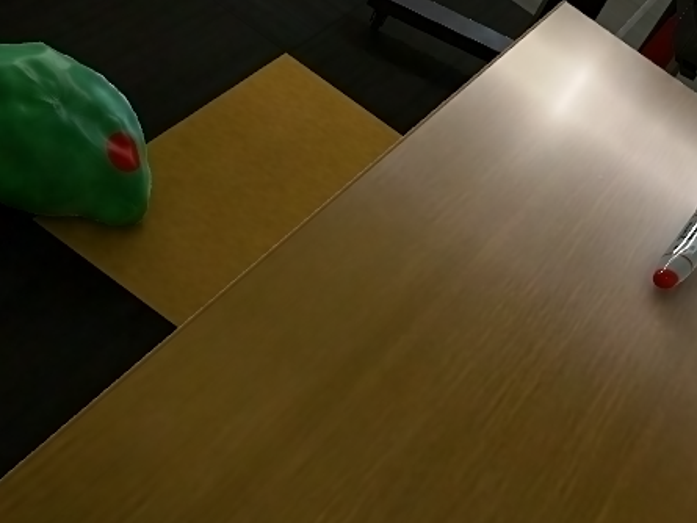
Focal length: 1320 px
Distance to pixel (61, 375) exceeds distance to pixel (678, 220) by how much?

About 71.0 centimetres

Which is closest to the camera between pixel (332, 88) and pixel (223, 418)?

Pixel (223, 418)

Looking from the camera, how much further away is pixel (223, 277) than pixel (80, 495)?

About 120.9 centimetres

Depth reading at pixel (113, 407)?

About 50.5 centimetres

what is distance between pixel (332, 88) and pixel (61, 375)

About 77.3 centimetres

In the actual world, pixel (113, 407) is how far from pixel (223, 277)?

About 117.9 centimetres

